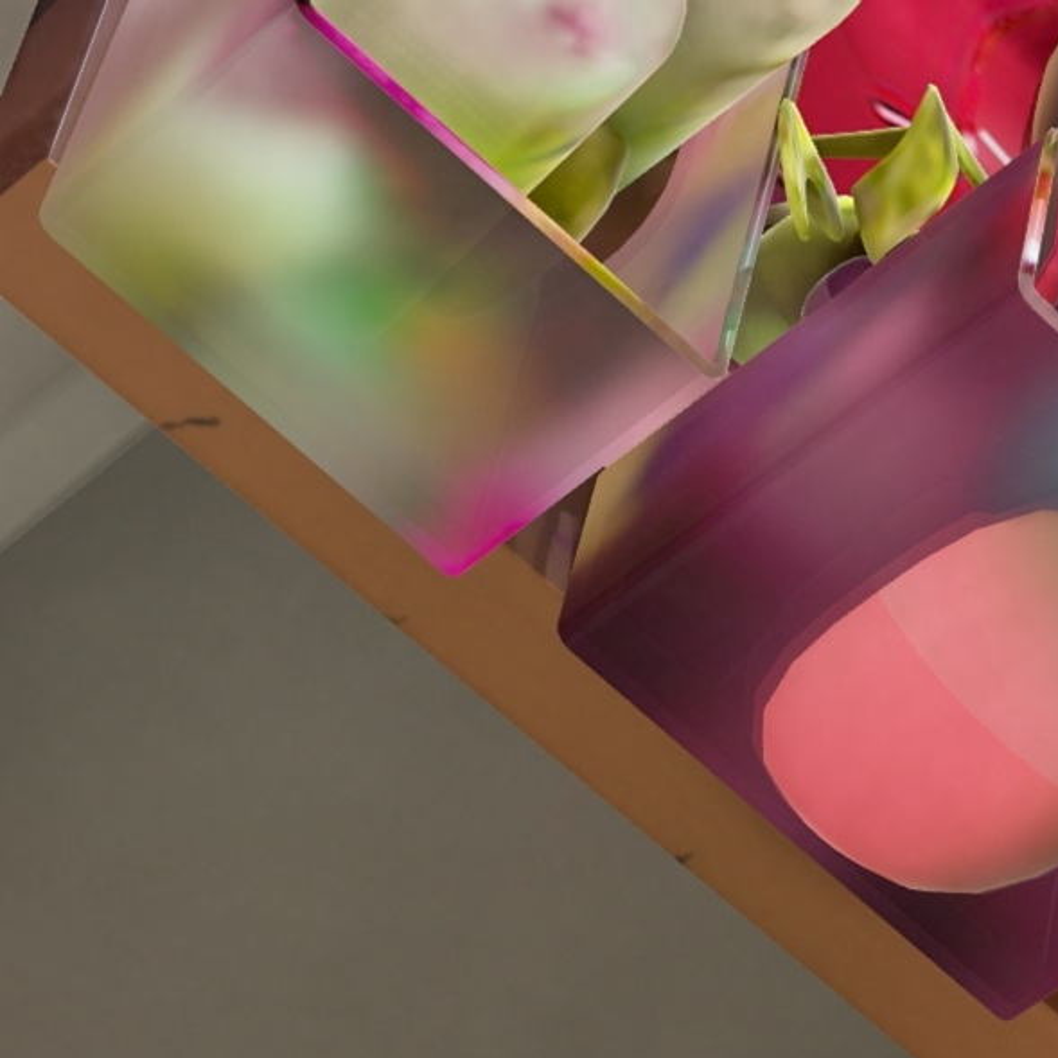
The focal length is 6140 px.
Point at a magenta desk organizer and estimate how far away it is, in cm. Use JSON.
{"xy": [931, 625], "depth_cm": 92.8}
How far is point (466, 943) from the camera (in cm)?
111.2
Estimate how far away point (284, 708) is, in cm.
108.5
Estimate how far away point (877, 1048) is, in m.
1.114
